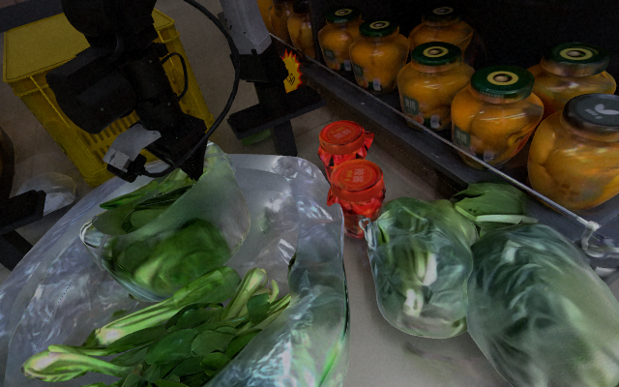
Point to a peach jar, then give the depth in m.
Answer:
[487,133], 0.517 m

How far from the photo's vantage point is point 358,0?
0.907m

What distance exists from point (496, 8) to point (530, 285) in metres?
0.575

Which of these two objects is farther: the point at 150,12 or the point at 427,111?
the point at 427,111

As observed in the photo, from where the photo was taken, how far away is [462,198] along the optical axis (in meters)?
0.548

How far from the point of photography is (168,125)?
47.9cm

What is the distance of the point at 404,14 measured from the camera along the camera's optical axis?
0.924 m

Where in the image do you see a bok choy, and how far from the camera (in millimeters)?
[178,179], 547 millimeters

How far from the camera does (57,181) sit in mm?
853

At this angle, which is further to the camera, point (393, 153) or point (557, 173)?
point (393, 153)

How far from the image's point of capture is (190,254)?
55.5 cm

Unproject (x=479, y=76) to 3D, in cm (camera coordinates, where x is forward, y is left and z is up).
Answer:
(53.1, -25.8, 17.7)

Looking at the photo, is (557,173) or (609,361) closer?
(609,361)

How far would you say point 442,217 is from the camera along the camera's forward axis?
505 millimetres

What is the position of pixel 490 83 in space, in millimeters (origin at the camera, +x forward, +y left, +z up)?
(514, -267, 161)

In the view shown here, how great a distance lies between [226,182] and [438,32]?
54.1 cm

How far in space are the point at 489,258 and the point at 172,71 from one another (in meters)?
0.802

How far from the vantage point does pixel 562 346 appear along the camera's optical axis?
36.8cm

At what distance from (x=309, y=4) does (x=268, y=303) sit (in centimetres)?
72.6
